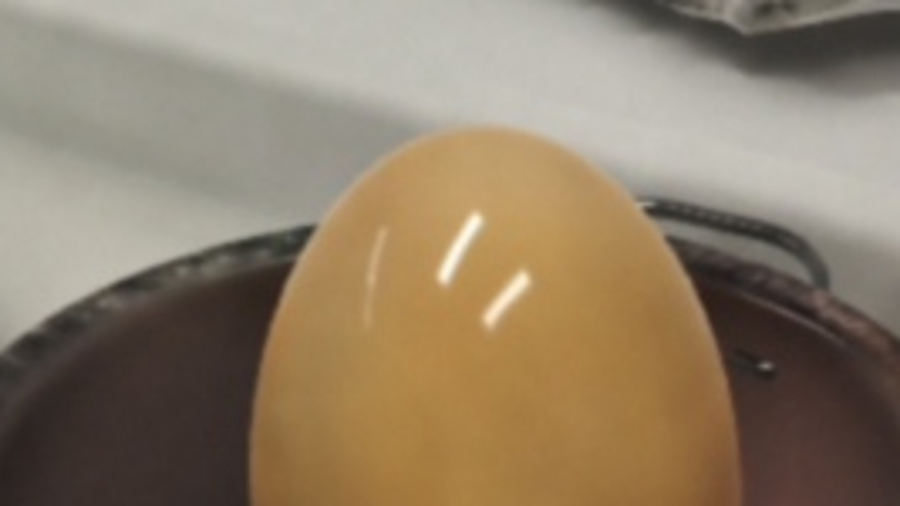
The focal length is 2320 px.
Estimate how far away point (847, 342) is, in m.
0.232
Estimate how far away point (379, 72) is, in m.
0.327
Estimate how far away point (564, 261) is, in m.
0.195
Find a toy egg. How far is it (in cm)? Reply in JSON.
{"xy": [554, 369], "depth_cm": 19.3}
